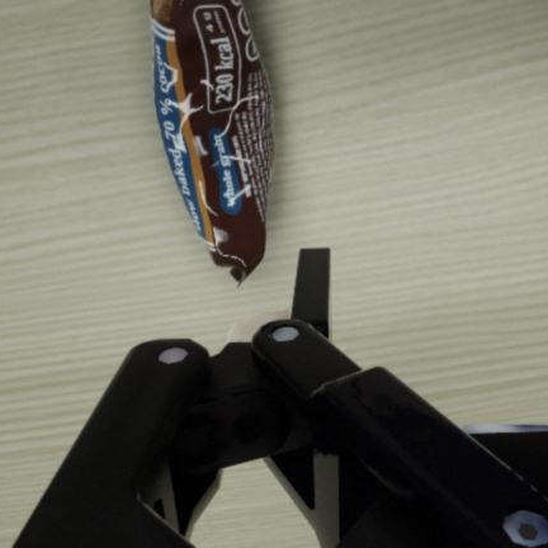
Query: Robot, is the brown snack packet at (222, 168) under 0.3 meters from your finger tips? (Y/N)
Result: Y.
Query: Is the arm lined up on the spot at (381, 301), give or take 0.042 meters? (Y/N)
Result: N.
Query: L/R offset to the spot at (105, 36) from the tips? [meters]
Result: 0.116 to the left
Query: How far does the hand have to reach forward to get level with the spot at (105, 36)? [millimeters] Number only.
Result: 104
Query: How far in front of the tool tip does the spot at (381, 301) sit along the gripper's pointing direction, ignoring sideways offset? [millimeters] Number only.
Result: 101
